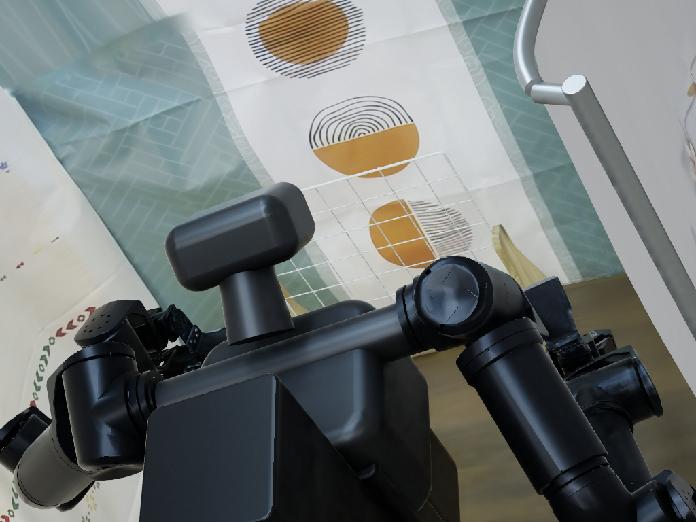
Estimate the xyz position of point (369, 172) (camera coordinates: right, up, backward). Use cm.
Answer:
(2.9, 12.0, -259.7)

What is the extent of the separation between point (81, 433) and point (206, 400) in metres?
0.295

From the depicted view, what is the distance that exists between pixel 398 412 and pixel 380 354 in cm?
6.5

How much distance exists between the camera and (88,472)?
221.8 centimetres

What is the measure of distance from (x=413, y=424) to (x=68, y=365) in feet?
1.328

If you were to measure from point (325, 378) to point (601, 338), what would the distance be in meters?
0.530

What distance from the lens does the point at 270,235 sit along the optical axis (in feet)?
6.654

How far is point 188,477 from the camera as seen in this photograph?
1.848 metres

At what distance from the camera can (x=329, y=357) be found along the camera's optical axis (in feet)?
6.799

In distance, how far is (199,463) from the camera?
6.080ft

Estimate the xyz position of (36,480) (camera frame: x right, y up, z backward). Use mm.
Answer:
(-378, -267, -2303)

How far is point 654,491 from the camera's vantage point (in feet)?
6.402

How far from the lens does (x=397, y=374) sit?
209.7cm

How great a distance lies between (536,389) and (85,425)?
527mm

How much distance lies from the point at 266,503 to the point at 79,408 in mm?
442

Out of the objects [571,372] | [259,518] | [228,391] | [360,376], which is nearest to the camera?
[259,518]

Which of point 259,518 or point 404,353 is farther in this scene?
point 404,353

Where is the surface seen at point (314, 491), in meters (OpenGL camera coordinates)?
(-0.033, -0.228, -1.877)

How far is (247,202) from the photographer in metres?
2.041

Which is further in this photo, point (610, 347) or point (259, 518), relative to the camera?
point (610, 347)

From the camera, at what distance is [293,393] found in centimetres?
206.2

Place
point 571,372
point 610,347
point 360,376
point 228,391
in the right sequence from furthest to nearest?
point 610,347
point 571,372
point 360,376
point 228,391

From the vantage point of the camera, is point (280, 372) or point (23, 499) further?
point (23, 499)
